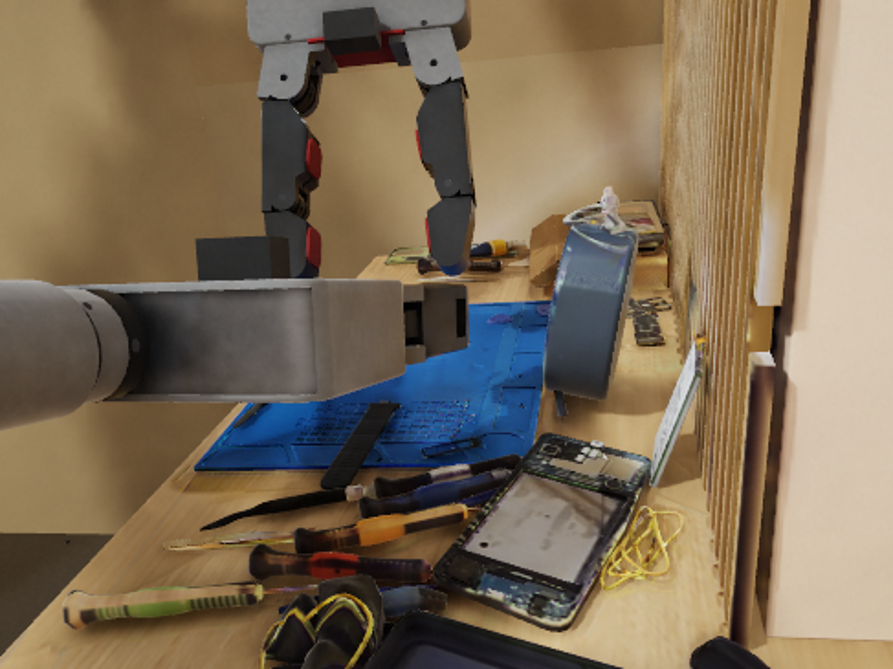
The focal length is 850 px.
Question: Actual length of the blue alarm clock, please.
Answer: 136 mm

Question: How far away does the blue alarm clock sit from the point where this was shot?
Answer: 534 mm

Question: How far away does the bunched black fabric sit from the point where this was shot?
Answer: 388 mm

Question: What's the depth of the opened phone at (580, 508) in this frame?
Answer: 472 mm

